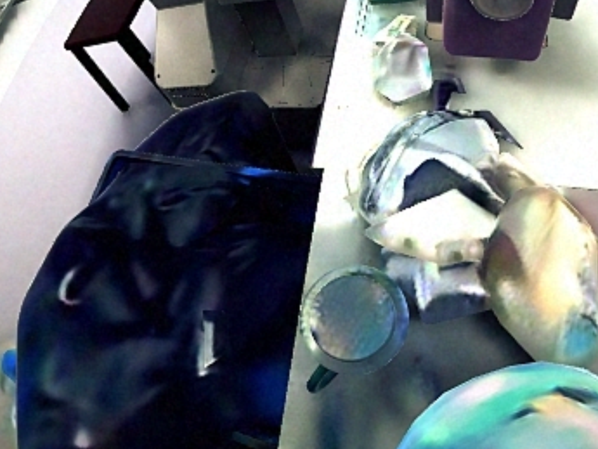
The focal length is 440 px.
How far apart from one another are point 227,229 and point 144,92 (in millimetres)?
1206

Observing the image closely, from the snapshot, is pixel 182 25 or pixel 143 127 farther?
pixel 143 127

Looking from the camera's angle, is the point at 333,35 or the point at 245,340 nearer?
the point at 245,340

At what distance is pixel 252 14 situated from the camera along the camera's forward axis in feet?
3.51

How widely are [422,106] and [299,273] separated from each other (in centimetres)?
29.9

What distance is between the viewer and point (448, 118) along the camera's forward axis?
0.49 m

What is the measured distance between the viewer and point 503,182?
1.459ft

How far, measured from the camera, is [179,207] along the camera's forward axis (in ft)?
2.36

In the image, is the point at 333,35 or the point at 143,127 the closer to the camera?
the point at 333,35

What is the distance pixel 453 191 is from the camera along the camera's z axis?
44.0 centimetres

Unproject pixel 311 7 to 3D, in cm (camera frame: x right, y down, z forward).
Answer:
(3.0, -68.2, 126.4)

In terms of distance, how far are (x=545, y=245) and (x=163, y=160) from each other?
66.8 centimetres

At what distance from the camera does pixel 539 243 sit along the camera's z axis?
1.191 feet

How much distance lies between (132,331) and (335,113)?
448 millimetres

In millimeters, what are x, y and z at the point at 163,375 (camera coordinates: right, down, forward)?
(-202, 222, 603)

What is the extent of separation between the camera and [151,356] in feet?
2.04

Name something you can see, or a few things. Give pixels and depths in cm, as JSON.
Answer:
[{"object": "dark garments", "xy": [210, 200], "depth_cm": 72.1}]

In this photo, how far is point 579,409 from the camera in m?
0.19
